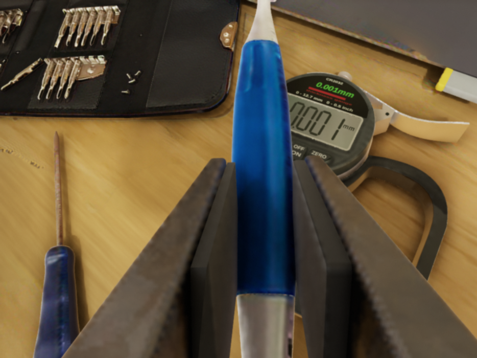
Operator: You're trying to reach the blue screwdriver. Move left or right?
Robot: left
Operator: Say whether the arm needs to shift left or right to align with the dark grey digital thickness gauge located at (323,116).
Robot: right
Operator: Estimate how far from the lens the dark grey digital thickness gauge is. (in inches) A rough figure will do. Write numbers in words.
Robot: seven inches
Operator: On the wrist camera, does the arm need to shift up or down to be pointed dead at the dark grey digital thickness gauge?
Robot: up
